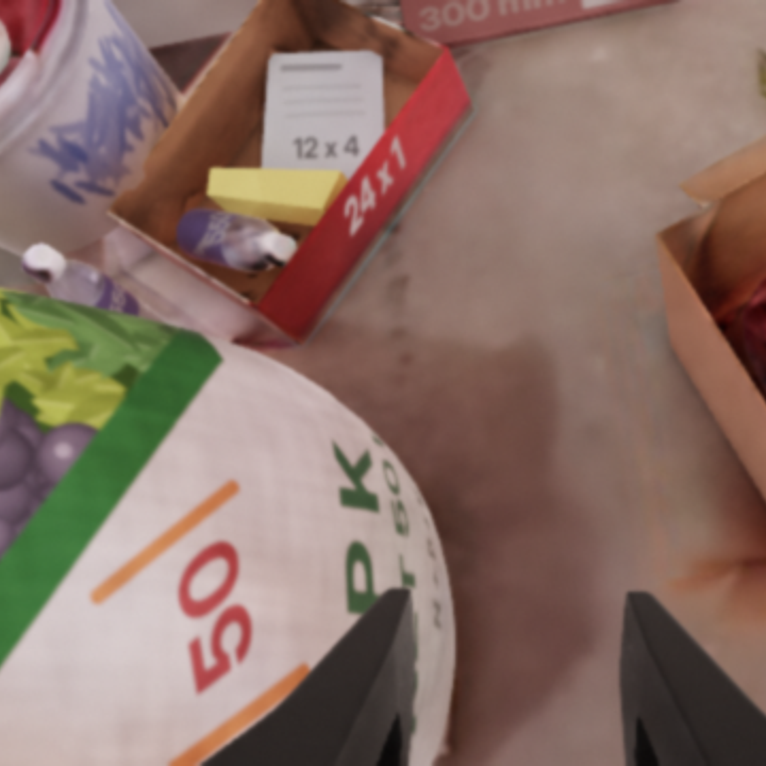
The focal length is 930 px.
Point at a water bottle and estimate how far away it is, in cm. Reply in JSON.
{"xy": [218, 235], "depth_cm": 92.9}
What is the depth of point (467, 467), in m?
0.909
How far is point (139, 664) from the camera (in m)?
0.409
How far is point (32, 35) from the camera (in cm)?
81.9
